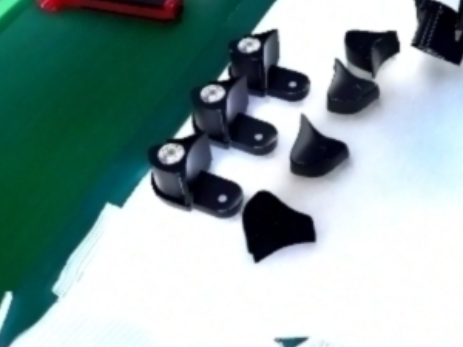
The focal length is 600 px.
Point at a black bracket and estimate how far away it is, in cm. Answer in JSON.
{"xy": [189, 176], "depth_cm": 59.2}
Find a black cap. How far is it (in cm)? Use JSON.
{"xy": [283, 224], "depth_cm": 56.1}
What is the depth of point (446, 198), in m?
0.60
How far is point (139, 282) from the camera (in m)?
0.57
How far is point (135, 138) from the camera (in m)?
0.70
